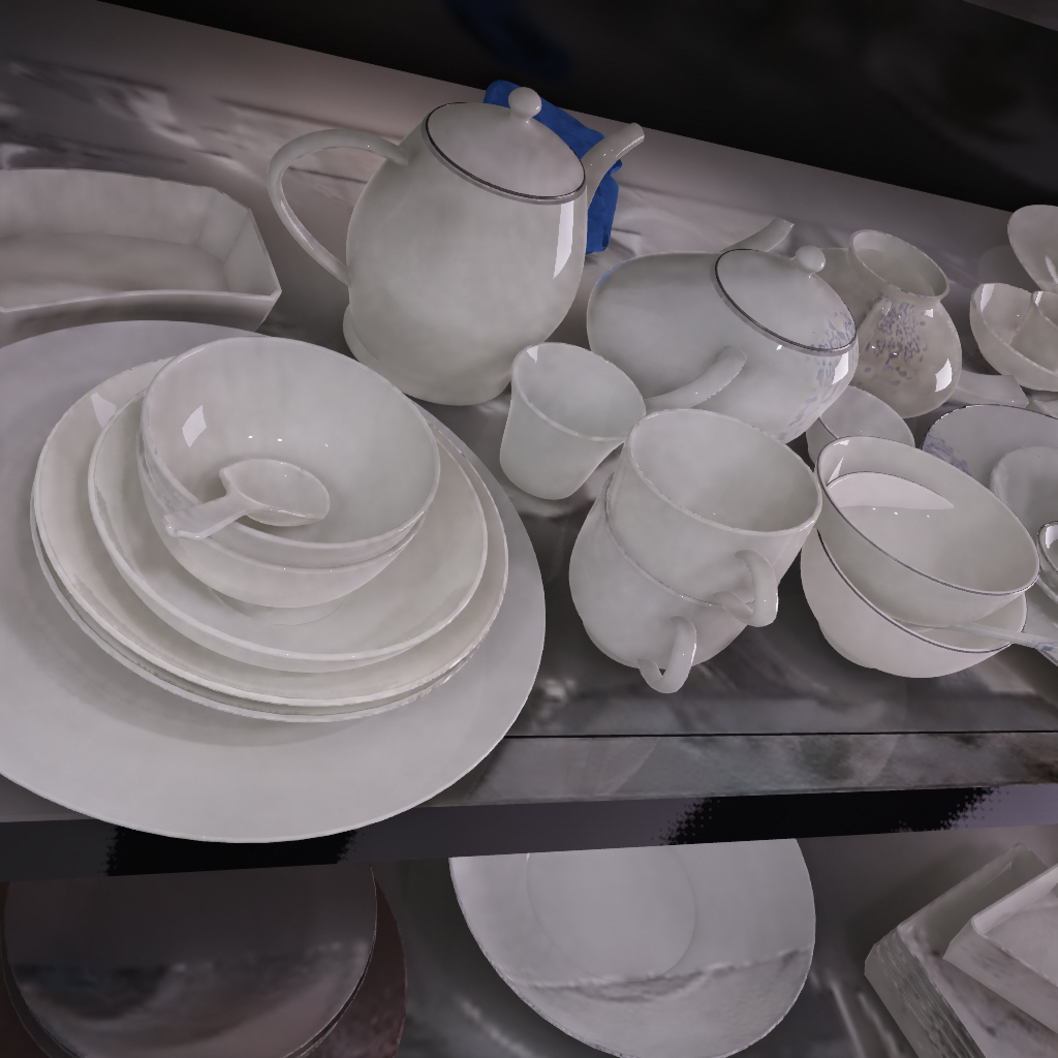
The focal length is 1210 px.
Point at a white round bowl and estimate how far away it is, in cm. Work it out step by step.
Location: (845, 603)
Opposite edges: (800, 575), (961, 669)
Size in pixels = sqrt((961 - 800)**2 + (669 - 575)**2) = 186 px
Physical size ~ 8.9 cm
Distance = focal length * physical size / size in pixels = 1210 * 8.9 / 186 = 57.9 cm
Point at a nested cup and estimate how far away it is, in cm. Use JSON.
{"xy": [723, 493], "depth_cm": 57.3}
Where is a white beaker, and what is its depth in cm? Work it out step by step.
Location: (576, 403)
Opposite edges: (502, 466), (608, 360)
Size in pixels = sqrt((608 - 502)**2 + (466 - 360)**2) = 150 px
Physical size ~ 7.9 cm
Distance = focal length * physical size / size in pixels = 1210 * 7.9 / 150 = 63.7 cm
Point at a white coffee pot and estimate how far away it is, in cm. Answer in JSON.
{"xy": [446, 275], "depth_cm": 59.0}
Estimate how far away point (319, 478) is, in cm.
50.3
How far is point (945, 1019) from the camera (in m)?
0.873
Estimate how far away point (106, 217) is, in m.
0.642
